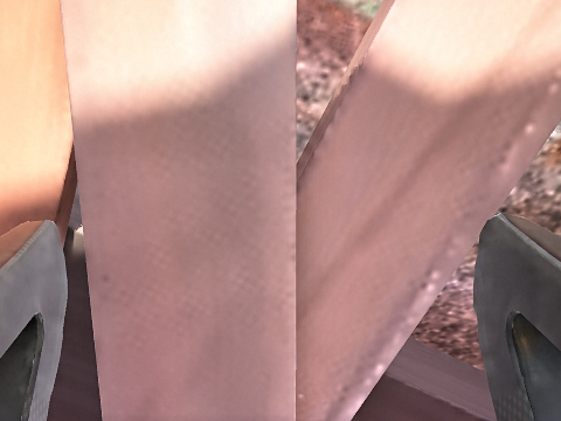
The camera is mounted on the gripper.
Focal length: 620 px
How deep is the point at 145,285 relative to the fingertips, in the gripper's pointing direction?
15 mm
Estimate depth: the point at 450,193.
133 mm
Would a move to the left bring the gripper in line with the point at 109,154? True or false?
True
